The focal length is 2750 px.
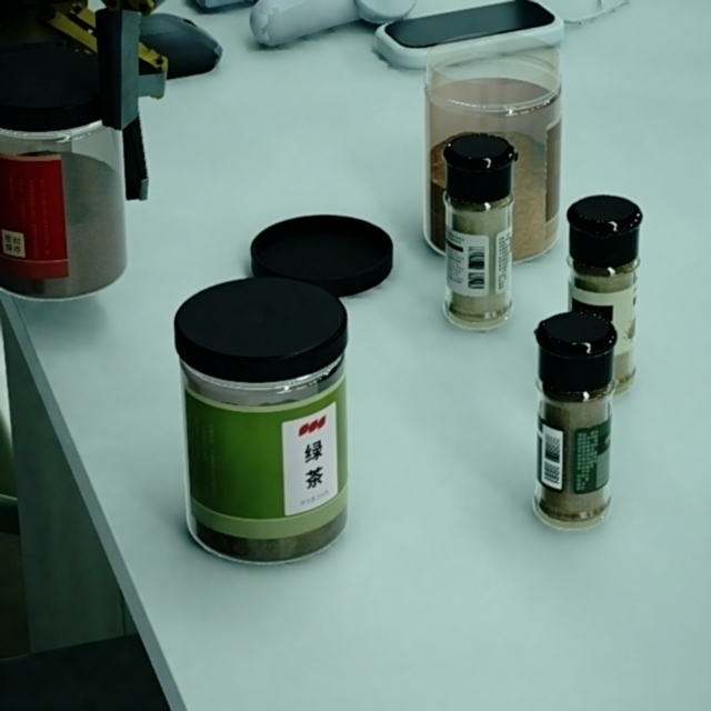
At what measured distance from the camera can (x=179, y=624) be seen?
1333mm

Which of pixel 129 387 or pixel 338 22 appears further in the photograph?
pixel 338 22

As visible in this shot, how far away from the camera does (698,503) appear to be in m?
1.420

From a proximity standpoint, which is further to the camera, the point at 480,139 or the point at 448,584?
the point at 480,139

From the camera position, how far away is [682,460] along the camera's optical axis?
1457 millimetres

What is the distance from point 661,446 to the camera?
147.1cm

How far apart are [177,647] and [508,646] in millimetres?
158

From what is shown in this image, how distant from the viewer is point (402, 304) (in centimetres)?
161.4

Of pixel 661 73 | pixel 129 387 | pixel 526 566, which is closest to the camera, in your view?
pixel 526 566

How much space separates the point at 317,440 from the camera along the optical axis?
4.425 ft

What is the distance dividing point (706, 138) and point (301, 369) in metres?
0.570

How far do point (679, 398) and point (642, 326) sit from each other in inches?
3.31

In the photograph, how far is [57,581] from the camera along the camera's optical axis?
2.072 meters

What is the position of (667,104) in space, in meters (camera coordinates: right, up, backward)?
(0.210, 0.169, -1.856)

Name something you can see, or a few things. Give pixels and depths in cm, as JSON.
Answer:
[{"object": "clear jar", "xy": [271, 472], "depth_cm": 134.6}, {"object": "spice bottle", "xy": [580, 469], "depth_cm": 137.9}]

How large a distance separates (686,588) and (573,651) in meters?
0.078

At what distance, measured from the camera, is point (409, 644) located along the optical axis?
1315mm

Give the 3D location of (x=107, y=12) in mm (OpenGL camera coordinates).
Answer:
(-133, 184, -1474)
